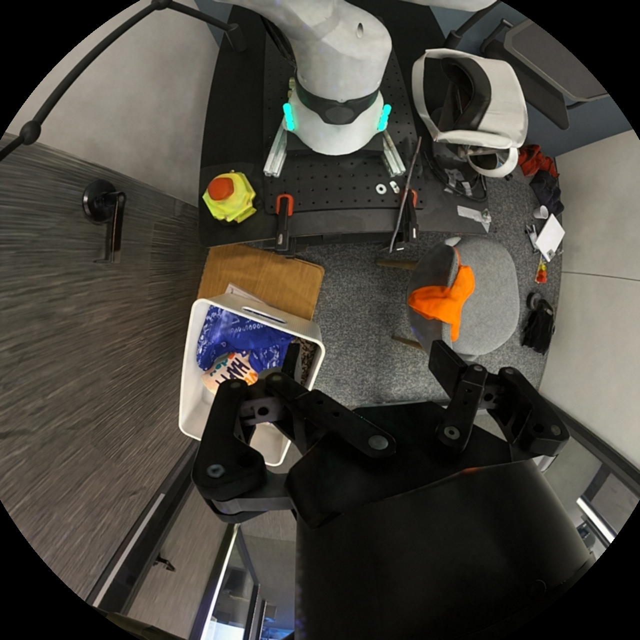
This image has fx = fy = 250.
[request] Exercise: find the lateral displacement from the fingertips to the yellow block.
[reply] Laterally, the yellow block lies away from the gripper tips by 0.182 meters left.
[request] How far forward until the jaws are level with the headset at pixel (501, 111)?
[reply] The axial distance from the jaws to the headset is 0.130 meters.
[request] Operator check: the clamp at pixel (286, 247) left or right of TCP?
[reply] The clamp at pixel (286, 247) is positioned to the gripper's left.
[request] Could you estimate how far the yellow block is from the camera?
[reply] The yellow block is at a depth of 0.346 meters.
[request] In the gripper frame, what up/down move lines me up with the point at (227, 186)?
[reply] The TCP, moving up or down in gripper coordinates to center on the point at (227, 186), needs to go 0.153 meters up.
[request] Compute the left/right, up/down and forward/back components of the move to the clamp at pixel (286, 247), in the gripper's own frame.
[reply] Measured from the fingertips in the gripper's frame, the clamp at pixel (286, 247) lies 0.087 meters left, 0.047 meters up and 0.276 meters forward.
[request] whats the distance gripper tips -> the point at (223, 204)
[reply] The point at (223, 204) sits 0.347 meters from the gripper's fingertips.
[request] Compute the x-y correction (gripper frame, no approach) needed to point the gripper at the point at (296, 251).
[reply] The alignment correction needed for the point at (296, 251) in the gripper frame is 0.080 meters left and 0.029 meters up.
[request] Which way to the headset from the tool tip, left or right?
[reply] Relative to the end effector, the headset falls on the right.
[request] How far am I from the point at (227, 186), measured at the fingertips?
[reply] The point at (227, 186) is located 0.333 meters from the end effector's fingertips.
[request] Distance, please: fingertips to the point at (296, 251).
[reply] From the fingertips, the distance to the point at (296, 251) comes to 0.402 meters.
